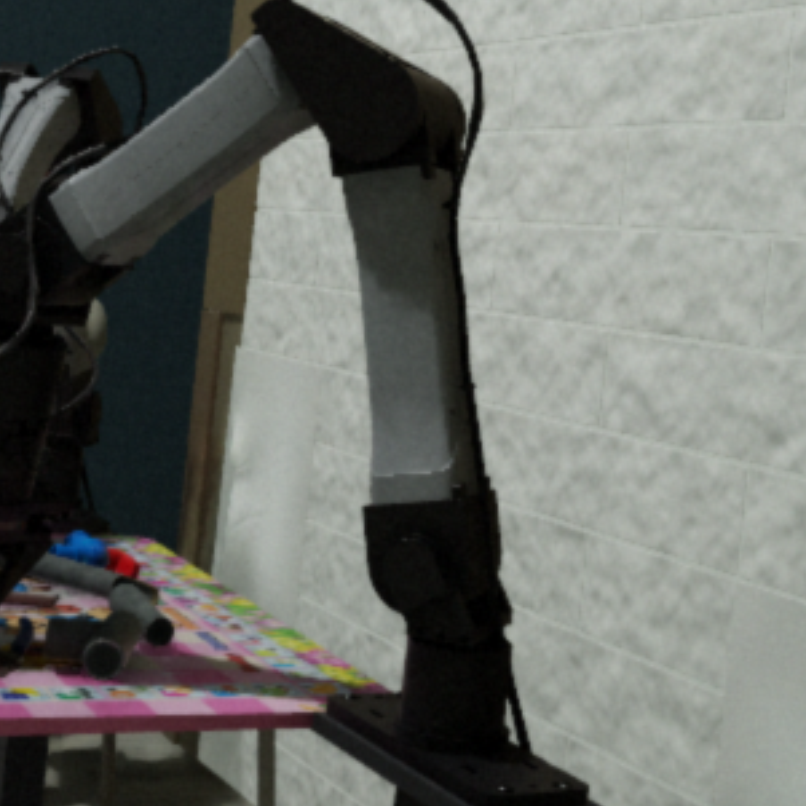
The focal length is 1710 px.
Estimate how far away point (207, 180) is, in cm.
106.0
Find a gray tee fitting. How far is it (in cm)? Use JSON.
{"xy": [87, 643], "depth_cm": 111.5}
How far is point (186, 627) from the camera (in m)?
1.263
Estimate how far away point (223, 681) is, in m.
1.119
